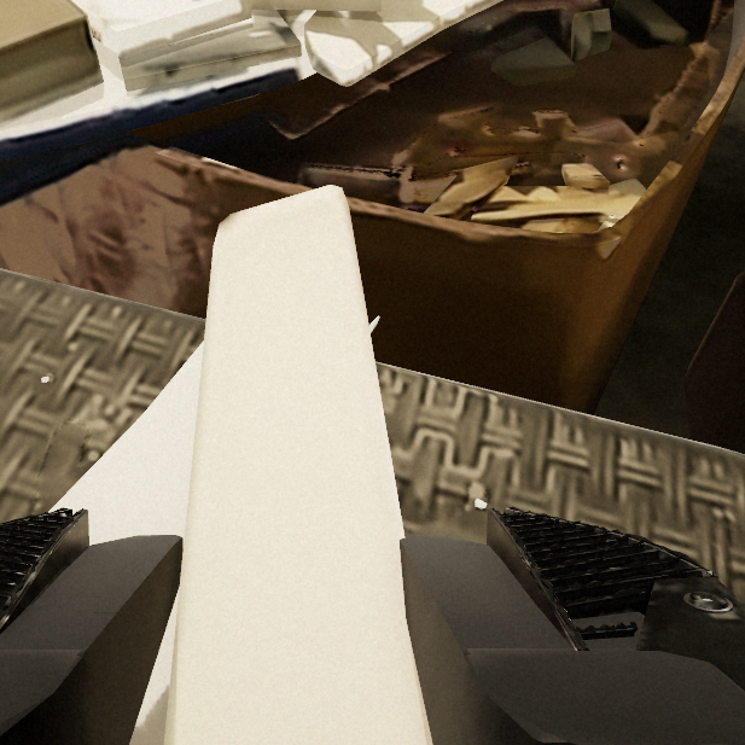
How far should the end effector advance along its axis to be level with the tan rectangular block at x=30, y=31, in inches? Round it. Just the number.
6

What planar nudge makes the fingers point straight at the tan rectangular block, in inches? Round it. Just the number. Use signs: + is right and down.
-4, -6

